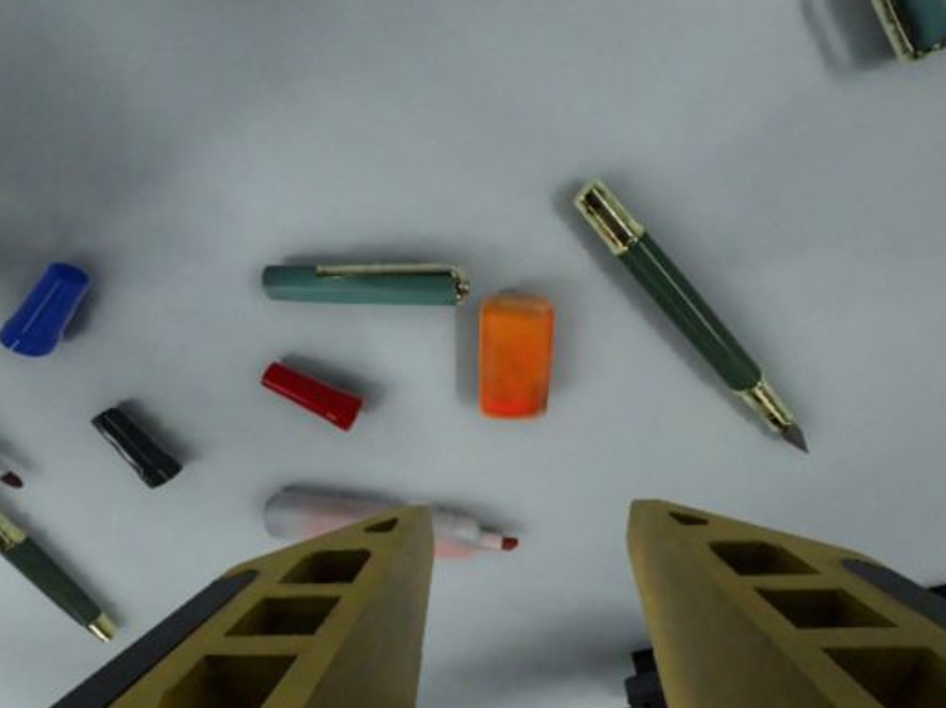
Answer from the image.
Q: How far past the fingertips, in the pointing direction, is the dark blue marker cap at (32,315)?
A: 60 mm
Q: How far past the fingertips, in the pointing direction, is the teal fountain pen cap at (313,280)?
A: 60 mm
Q: How far past the fingertips, in the pointing direction, is the dark green fountain pen at (736,368)?
A: 62 mm
